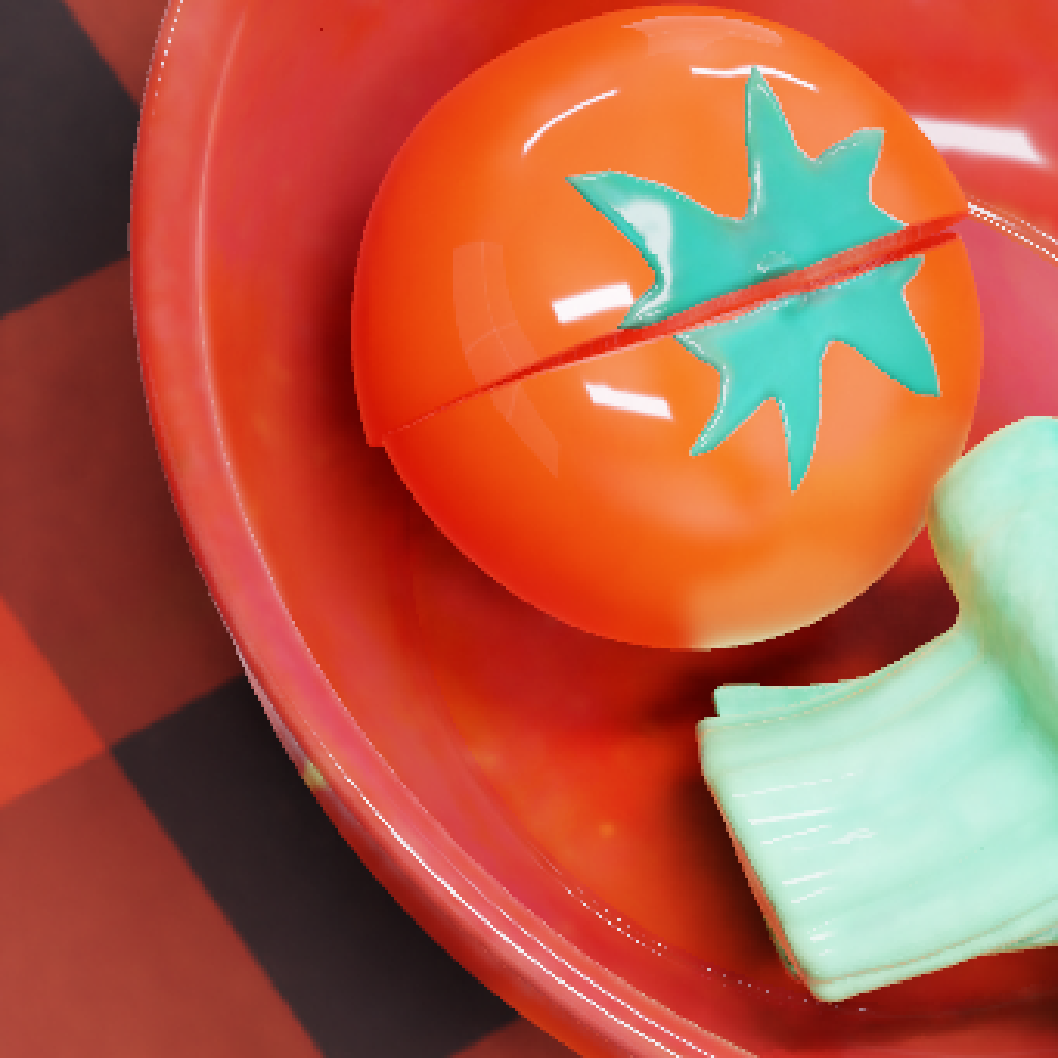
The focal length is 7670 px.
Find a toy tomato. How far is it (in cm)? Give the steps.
Location: (708, 271)
Endpoints: (447, 93), (905, 552)
Size in pixels = √((905 - 447)² + (552 - 93)²) = 648 px
Physical size ≈ 5.8 cm
Depth = focal length · physical size / size in pixels = 7670 · 5.8 / 648 = 68.7 cm
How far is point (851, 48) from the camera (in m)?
0.735
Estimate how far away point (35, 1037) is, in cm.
67.8
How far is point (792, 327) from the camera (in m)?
0.678
